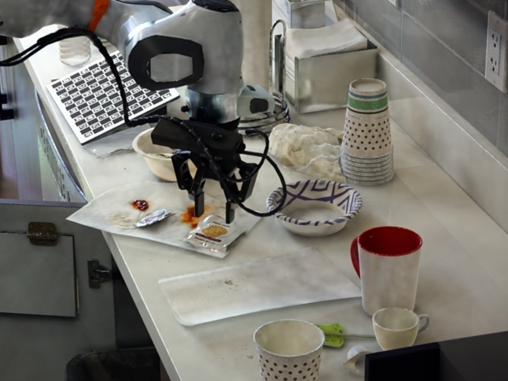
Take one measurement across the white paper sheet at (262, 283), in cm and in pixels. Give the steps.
True span ≈ 26.3 cm
Edge pixels: (167, 300), (338, 270)
Apparent span = √((338 - 167)² + (300 - 270)²) = 174 px
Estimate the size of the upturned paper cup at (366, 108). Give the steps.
True span ≈ 13.5 cm
Edge pixels: (366, 78), (366, 158)
Apparent span = 158 - 78 = 80 px
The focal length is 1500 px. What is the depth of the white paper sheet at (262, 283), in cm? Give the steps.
Depth = focal length · true span / apparent span = 1500 · 26.3 / 174 = 226.7 cm
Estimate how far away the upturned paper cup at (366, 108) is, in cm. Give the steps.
Depth = focal length · true span / apparent span = 1500 · 13.5 / 80 = 253.1 cm
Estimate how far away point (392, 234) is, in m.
2.136
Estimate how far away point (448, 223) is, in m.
2.371
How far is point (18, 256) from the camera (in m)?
2.628
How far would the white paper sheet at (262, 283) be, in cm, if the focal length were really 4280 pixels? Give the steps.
Depth = focal length · true span / apparent span = 4280 · 26.3 / 174 = 646.9 cm
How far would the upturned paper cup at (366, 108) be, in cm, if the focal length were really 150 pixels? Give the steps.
Depth = focal length · true span / apparent span = 150 · 13.5 / 80 = 25.3 cm
